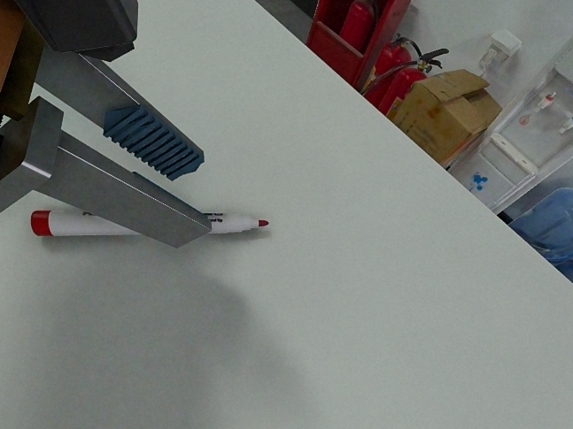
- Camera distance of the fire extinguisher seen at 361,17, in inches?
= 58.5
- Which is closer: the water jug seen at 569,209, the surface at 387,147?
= surface at 387,147
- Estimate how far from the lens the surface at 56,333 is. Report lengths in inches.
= 5.6
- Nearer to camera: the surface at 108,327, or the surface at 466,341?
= surface at 108,327
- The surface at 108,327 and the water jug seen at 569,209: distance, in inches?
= 60.3
